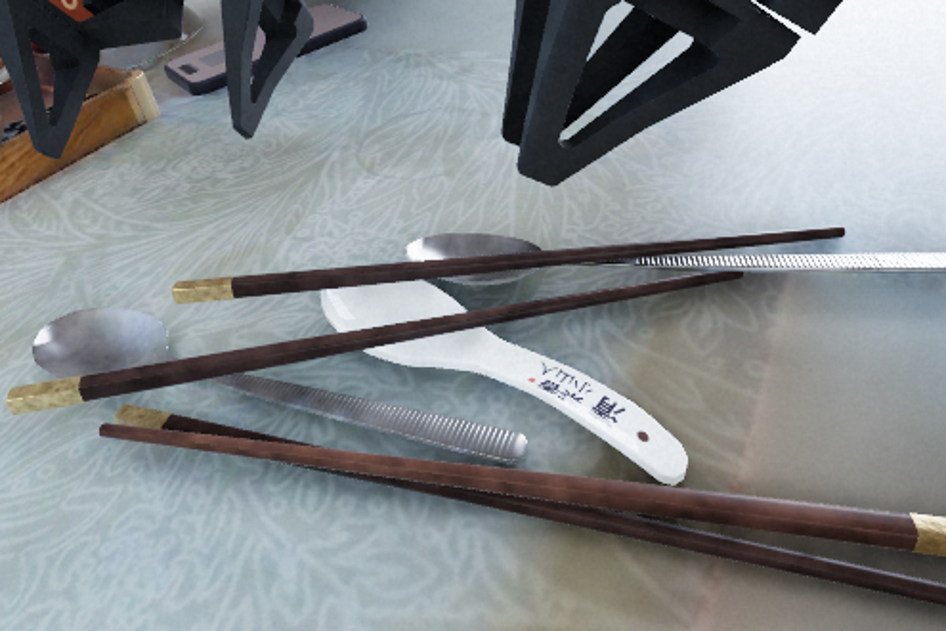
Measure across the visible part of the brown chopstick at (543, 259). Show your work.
Actual size: about 24.9 cm
Opposite edges: (172, 293), (846, 232)
Size in the image = sqrt((846 - 172)^2 + (293 - 232)^2) = 677 px
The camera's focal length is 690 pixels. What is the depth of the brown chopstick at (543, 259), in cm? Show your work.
Distance from the camera = focal length * actual size / size in the image = 690 * 24.9 / 677 = 25.4 cm
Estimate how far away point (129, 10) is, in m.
0.361
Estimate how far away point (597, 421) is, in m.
0.197
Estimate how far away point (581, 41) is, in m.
0.183
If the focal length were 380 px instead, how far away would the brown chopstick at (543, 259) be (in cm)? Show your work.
Distance from the camera = focal length * actual size / size in the image = 380 * 24.9 / 677 = 14.0 cm
